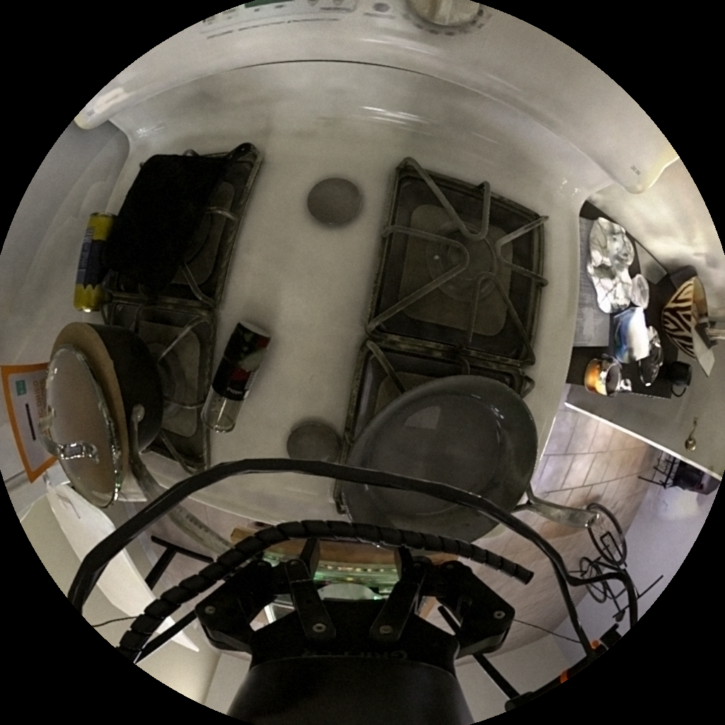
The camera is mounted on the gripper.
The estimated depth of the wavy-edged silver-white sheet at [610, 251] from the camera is 38.6 centimeters.
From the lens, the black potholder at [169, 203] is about 20.9 centimeters away.
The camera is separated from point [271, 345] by 28.0 centimeters.
